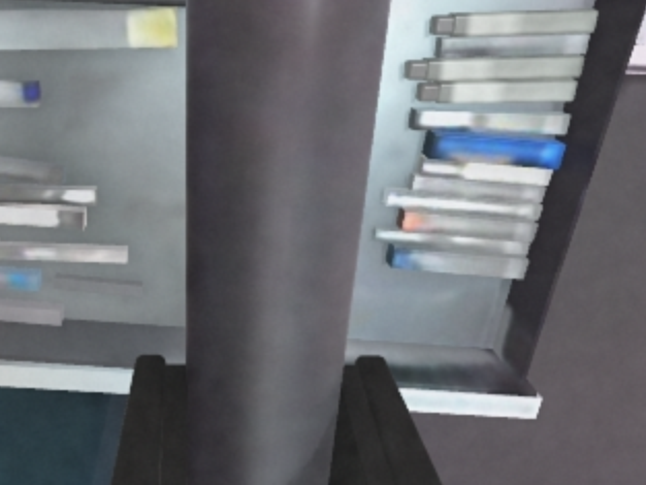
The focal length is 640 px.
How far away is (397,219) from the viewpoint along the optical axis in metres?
0.543

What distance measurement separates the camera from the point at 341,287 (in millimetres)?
75

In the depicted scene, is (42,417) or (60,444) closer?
(60,444)

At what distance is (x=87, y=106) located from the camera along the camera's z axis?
46.5 centimetres

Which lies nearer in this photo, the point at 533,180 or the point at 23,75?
the point at 23,75

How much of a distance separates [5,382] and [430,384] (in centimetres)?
33.9

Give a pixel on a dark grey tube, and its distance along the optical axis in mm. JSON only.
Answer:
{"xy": [300, 182], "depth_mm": 66}

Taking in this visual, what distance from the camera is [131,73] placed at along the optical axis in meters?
0.463

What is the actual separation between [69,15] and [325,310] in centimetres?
42.0

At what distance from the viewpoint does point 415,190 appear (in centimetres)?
52.4

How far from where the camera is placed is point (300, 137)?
0.210ft

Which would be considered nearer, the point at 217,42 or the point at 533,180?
the point at 217,42

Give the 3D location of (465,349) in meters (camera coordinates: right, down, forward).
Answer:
(0.120, 0.095, 0.598)

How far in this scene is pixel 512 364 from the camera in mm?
571

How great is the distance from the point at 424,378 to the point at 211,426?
476mm

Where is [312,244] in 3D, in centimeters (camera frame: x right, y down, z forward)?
(-0.1, 0.0, 6.9)

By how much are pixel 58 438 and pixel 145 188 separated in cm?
21.7

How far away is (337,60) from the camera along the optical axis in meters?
0.062
